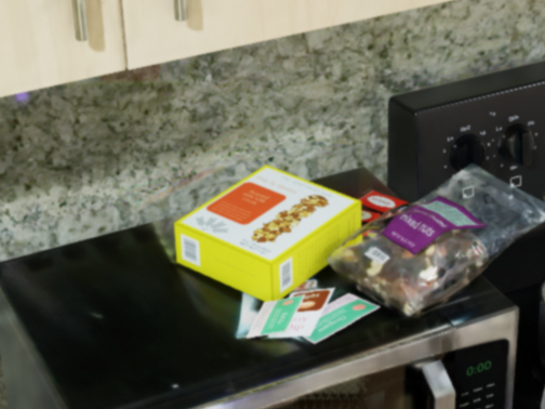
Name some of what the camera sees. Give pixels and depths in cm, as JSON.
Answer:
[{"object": "packet", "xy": [314, 309], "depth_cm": 150.6}, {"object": "yellow box", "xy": [280, 237], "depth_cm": 154.0}]

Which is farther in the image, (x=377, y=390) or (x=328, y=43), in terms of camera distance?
(x=328, y=43)

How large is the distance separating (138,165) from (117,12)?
1.494ft

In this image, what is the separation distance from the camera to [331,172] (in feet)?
6.116

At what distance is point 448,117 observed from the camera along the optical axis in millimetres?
1787

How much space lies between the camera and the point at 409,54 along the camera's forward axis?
1831 mm

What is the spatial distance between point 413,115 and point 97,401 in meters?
0.578

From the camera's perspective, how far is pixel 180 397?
1.402m

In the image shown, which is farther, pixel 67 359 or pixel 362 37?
pixel 362 37

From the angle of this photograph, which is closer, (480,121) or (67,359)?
(67,359)

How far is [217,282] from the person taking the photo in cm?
156.2

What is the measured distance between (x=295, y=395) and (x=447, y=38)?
1.975 feet

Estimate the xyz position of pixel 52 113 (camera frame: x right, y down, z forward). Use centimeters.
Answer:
(-24.5, -10.2, 166.3)

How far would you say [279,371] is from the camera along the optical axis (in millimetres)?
1430

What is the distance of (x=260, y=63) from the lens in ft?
5.731

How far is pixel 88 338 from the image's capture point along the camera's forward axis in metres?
1.484

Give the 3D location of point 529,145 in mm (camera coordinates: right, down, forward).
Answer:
(314, -72, 1815)

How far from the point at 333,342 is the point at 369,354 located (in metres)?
0.040
